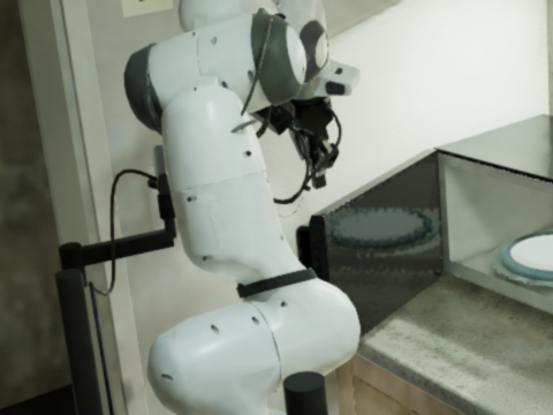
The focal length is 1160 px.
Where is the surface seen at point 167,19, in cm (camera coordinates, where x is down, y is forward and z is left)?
(-30.4, 187.3, 17.6)

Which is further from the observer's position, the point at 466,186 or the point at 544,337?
the point at 466,186

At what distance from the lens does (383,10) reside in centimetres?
209.8

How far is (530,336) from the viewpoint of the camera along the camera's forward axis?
2.02 m

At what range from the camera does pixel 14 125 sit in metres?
3.62

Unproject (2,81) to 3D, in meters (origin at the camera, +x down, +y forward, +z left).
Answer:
(-0.387, 3.566, 0.839)

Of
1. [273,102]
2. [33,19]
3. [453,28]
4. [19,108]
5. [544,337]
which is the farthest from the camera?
[19,108]

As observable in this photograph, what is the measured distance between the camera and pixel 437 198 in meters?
2.19

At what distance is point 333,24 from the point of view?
6.716 feet

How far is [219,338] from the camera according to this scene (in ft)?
4.09

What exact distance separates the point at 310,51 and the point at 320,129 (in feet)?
0.64

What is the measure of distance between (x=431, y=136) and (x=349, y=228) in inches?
14.74

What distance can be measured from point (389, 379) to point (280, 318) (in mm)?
848

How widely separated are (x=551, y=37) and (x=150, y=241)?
3.422 feet

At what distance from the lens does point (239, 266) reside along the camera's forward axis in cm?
126.5

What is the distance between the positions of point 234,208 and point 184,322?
0.457 ft

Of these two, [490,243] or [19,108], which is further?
[19,108]

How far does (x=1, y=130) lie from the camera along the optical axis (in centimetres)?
360.1

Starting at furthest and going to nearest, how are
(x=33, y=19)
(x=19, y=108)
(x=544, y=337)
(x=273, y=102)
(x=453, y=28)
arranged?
(x=19, y=108) > (x=453, y=28) > (x=544, y=337) > (x=33, y=19) > (x=273, y=102)

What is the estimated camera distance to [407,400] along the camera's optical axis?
80.60 inches

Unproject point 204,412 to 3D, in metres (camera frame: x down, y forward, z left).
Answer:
(0.221, 1.250, 0.078)

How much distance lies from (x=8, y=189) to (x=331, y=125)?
1826 millimetres
